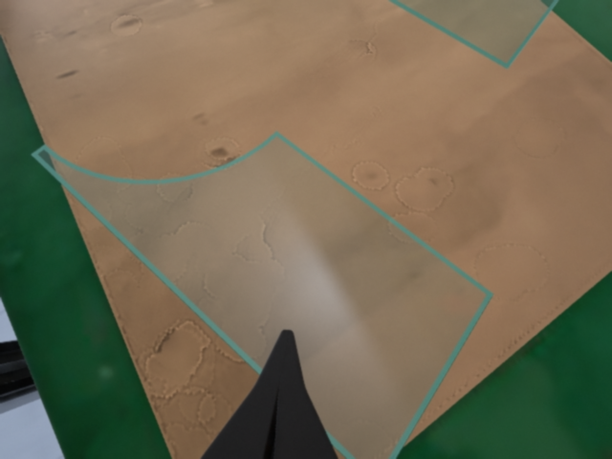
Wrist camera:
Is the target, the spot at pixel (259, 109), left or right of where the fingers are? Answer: left
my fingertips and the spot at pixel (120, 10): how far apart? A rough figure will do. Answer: 24 centimetres
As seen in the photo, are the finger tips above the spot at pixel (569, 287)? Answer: no
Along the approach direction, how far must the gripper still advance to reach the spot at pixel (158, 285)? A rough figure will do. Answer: 2 centimetres
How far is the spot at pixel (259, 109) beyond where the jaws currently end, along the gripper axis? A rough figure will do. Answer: 9 centimetres
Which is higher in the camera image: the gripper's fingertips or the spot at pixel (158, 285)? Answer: the spot at pixel (158, 285)
